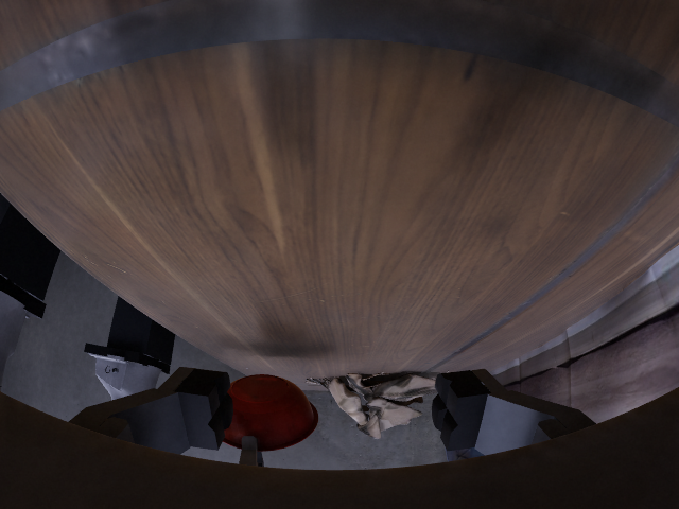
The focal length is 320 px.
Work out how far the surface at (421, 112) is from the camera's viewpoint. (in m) 0.117 m.
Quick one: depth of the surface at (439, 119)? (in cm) 11.9 cm.
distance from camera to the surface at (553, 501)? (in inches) 1.0 in.
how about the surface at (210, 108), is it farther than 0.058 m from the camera Yes.
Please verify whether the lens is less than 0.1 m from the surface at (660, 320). No.
